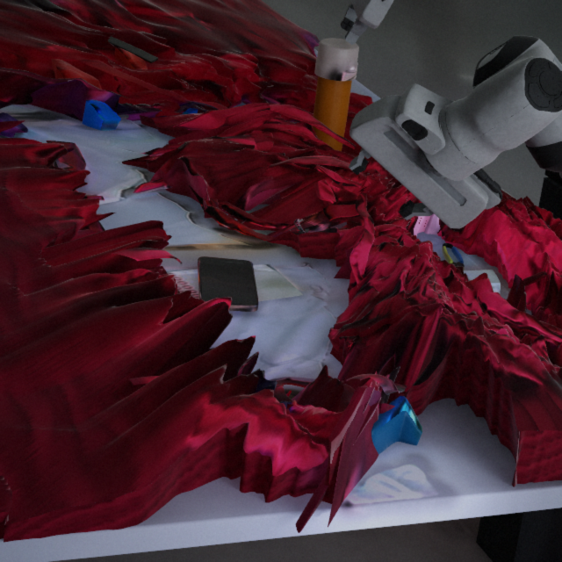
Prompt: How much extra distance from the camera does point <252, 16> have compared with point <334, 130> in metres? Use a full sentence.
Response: Point <252, 16> is more remote from the camera than point <334, 130> by 0.77 m.

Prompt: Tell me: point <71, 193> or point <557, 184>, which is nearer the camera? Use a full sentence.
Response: Of point <71, 193> and point <557, 184>, the one in front from the camera's view is point <71, 193>.

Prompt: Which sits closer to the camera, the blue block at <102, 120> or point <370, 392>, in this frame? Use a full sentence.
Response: Comparing how far the blue block at <102, 120> and point <370, 392> are from the camera, the nearer is point <370, 392>.

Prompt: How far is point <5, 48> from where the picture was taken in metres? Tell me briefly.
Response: The distance between the lens and point <5, 48> is 3.07 m.

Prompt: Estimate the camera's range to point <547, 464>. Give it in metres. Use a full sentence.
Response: Relative to the camera, point <547, 464> sits at a depth of 1.84 m.

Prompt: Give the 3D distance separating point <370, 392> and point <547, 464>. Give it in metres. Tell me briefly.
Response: The estimated distance from point <547, 464> to point <370, 392> is 0.22 m.

